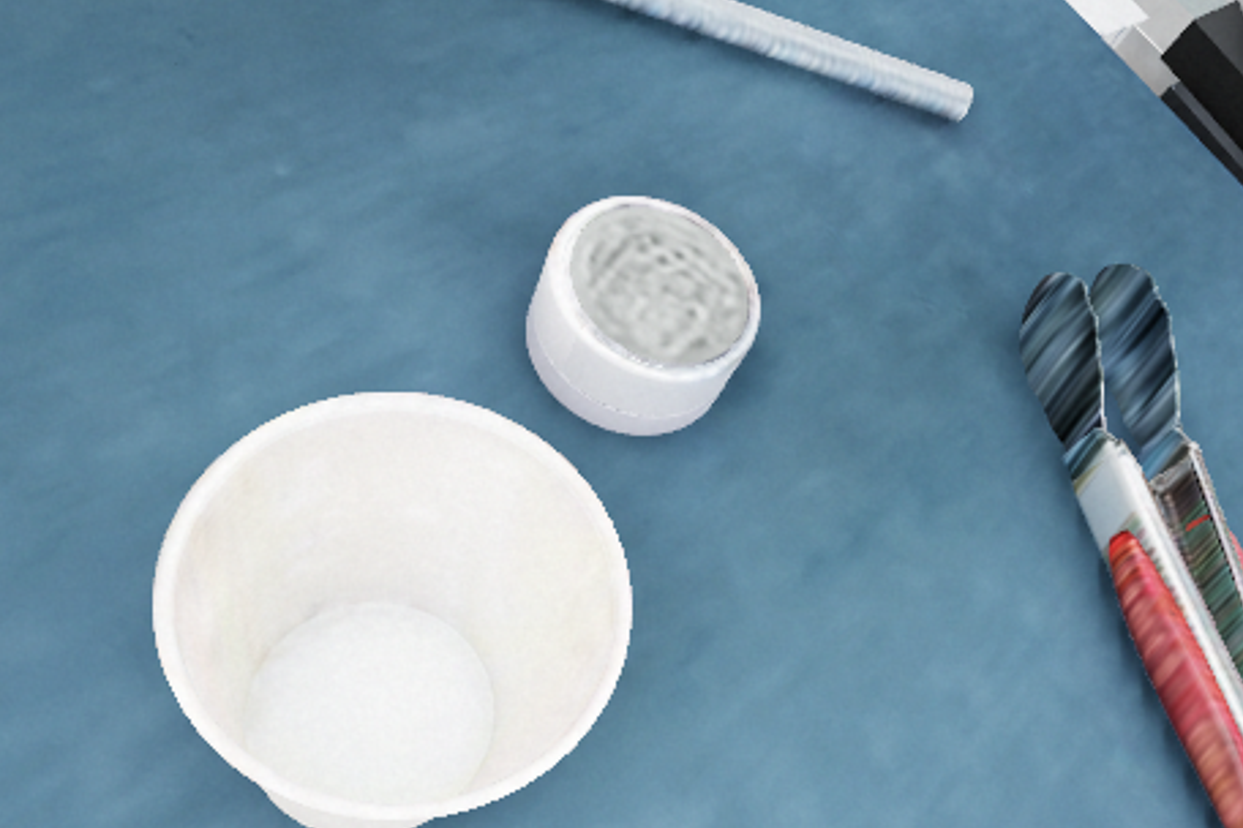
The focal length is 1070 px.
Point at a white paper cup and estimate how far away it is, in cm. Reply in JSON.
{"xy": [453, 657], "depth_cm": 25.7}
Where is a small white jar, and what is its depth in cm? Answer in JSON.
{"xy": [666, 314], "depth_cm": 29.1}
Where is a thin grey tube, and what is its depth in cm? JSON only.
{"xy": [876, 66], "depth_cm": 40.2}
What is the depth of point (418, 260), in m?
0.306
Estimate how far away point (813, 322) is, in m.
0.354
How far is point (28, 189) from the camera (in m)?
0.271
